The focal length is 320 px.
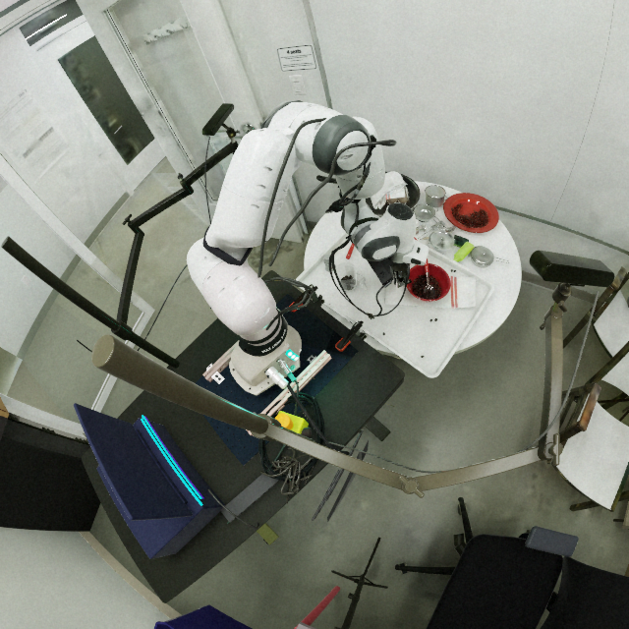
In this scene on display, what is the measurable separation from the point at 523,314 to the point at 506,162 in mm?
974

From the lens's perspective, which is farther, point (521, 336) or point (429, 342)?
point (521, 336)

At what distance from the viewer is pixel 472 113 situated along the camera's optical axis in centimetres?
108.6

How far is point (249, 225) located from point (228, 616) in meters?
2.00

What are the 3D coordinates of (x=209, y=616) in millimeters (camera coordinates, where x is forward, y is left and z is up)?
(1100, 561, -1619)

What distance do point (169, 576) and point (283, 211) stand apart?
205.8 cm

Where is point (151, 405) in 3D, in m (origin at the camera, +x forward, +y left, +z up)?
(0.947, 0.545, -0.305)

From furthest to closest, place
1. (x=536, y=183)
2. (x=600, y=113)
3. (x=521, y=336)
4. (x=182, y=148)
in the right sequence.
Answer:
(x=182, y=148) → (x=521, y=336) → (x=536, y=183) → (x=600, y=113)

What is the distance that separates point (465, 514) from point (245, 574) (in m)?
1.21

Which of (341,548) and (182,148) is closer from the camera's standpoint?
(341,548)

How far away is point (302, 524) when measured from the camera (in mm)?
1434

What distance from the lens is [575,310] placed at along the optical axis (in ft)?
5.37

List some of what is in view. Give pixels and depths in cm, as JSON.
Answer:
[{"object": "laptop", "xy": [147, 475], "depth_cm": 62.8}, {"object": "red bowl", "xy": [439, 277], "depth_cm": 111.4}, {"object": "red plate", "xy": [469, 199], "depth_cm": 129.5}]

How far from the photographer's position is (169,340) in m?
2.17

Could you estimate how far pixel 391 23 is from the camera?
2.845 feet

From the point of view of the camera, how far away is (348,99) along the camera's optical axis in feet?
4.24

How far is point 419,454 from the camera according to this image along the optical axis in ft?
4.91

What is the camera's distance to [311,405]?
84.2 cm
